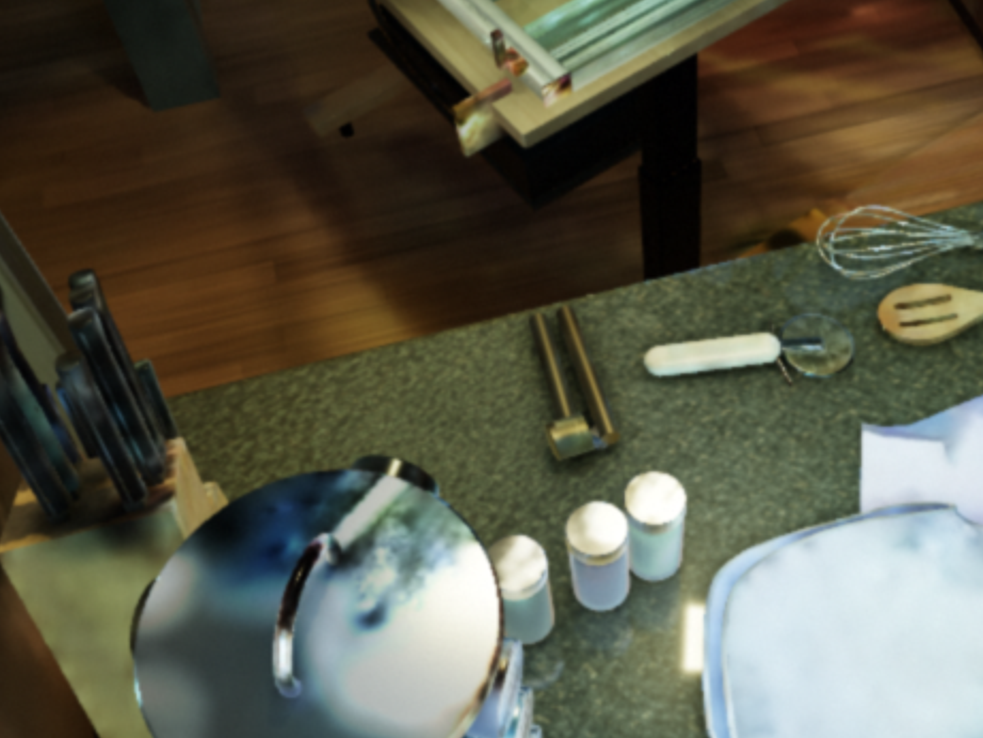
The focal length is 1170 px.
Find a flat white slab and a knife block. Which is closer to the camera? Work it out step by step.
Flat white slab: pixel (935, 672), depth ≈ 80.0 cm
Knife block: pixel (137, 459), depth ≈ 69.5 cm
Depths: 69.5 < 80.0
Closer to the camera: knife block
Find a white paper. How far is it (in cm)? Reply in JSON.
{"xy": [977, 442], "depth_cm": 91.5}
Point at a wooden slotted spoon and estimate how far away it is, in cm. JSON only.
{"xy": [969, 303], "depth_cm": 97.1}
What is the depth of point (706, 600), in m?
0.857
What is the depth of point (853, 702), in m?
0.796
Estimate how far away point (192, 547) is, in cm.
53.9
